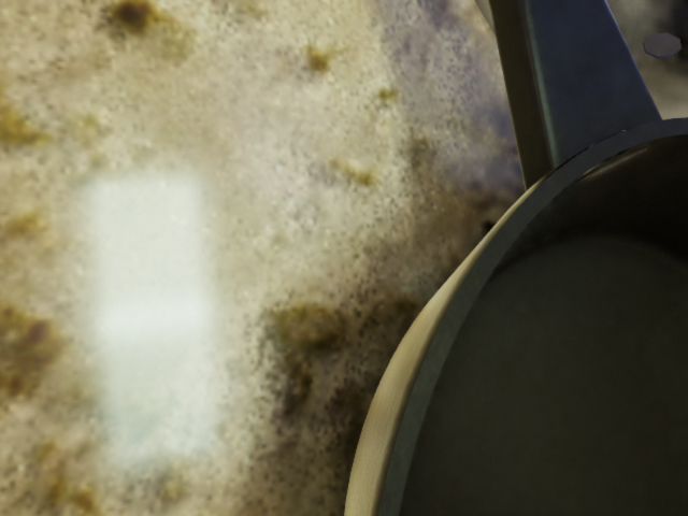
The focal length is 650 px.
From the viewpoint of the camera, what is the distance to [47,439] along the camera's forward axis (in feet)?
0.300

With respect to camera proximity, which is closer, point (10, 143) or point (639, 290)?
point (10, 143)

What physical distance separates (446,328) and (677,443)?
0.312 feet

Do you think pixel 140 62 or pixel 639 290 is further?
pixel 639 290

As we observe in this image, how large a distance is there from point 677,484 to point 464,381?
0.065 m

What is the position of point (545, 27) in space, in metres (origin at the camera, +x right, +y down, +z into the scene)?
(0.031, -0.035, 0.099)

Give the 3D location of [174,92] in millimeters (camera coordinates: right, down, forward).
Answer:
(-27, -27, 104)

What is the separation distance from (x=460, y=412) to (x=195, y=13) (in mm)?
84

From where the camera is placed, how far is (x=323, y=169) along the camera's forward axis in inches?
4.57

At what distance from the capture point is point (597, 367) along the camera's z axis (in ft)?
0.451

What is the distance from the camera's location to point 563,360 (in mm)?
133

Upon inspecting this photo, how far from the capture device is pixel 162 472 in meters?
0.098

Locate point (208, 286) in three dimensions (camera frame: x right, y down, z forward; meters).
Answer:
(-0.022, 0.005, 0.104)

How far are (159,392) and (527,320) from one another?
7.2cm

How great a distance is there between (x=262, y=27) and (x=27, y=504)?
0.273 feet

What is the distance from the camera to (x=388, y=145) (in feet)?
0.404

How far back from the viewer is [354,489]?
0.100 m

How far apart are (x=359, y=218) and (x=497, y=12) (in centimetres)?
4.1

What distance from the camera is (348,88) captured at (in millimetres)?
120

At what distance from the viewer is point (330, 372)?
11.3 centimetres

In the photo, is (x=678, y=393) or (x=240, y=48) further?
(x=678, y=393)
